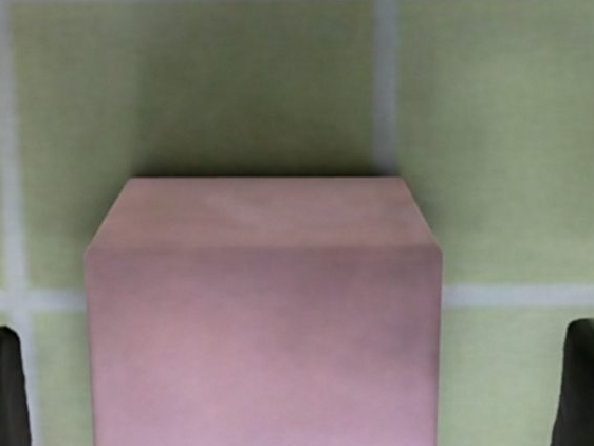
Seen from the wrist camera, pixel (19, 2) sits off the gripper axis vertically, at 3 cm up.
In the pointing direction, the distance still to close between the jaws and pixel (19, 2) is 4 cm.
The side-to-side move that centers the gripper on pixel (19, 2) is 3 cm to the left.
